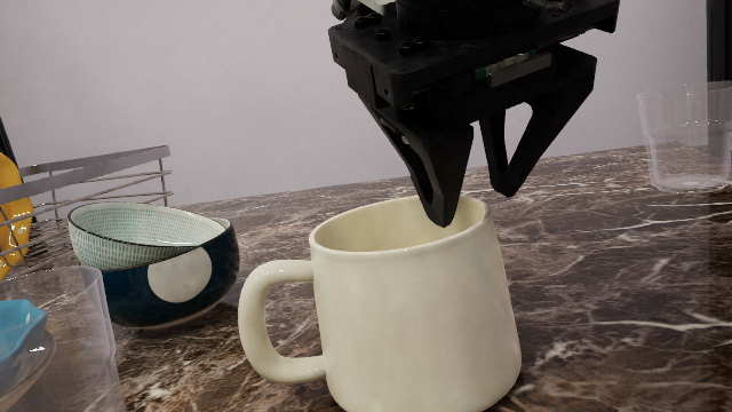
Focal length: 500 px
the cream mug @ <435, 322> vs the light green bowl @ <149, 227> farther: light green bowl
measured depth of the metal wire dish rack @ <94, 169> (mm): 566
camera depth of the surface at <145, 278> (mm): 335
